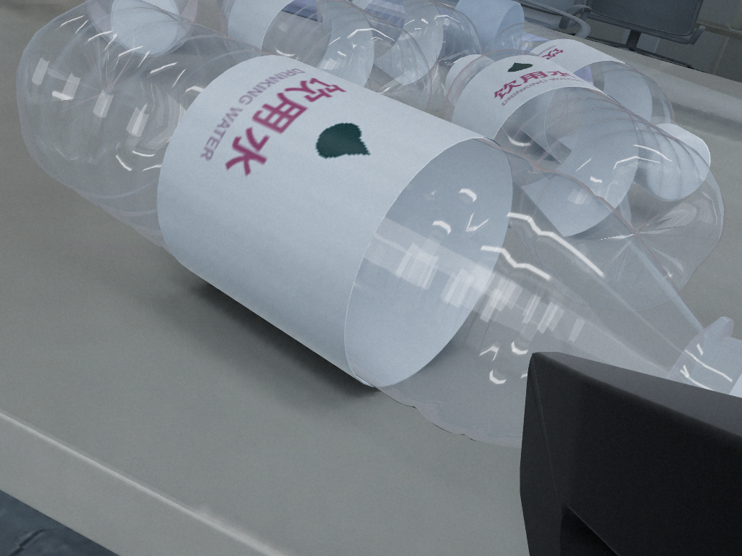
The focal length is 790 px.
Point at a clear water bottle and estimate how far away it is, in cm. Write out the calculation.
Position in the image: (274, 198)
Edges: (304, 345), (437, 117)
Size in the image = √((437 − 304)² + (345 − 117)²) = 264 px
Real size ≈ 5.5 cm
Distance from the camera = focal length × real size ÷ size in the image = 790 × 5.5 ÷ 264 = 16.5 cm
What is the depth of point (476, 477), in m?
0.157
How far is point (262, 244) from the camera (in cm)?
16.1
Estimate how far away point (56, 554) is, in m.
1.044
